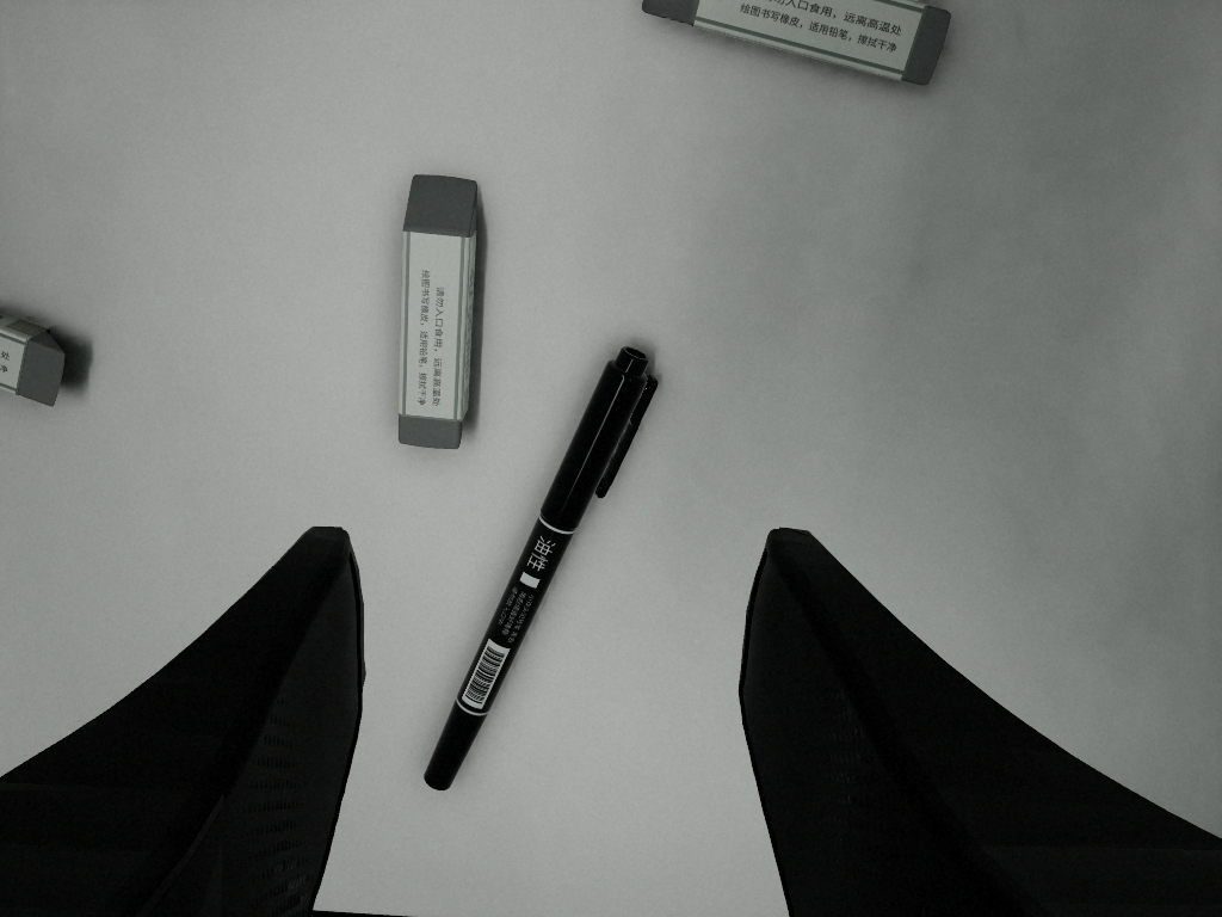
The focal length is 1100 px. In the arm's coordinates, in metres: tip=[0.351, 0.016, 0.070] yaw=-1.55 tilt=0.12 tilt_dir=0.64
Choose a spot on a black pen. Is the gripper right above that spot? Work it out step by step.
Black pen: at (545, 536)
Going straight down, the gripper lands at: (609, 285)
Error right in the image ≈ -0.013 m
Error up in the image ≈ -0.064 m
Image right, in the arm's axes = (cos(yaw), sin(yaw)) = (cos(-1.55), sin(-1.55)) = (0.021, -1.000)
Image up, in the arm's axes = (-sin(yaw), cos(yaw)) = (1.000, 0.021)
Move = error right · image right + error up · image up = -0.013 · (0.021, -1.000) + (-0.064) · (1.000, 0.021) = (-0.064, 0.012) m
Target = tip + move = (0.351, 0.016) + (-0.064, 0.012) = (0.287, 0.028) m
Length of the move = √((-0.064)² + 0.012²) = 0.065 m
Lined up (within 0.02 m)? 0.065 ≥ 0.02, so no
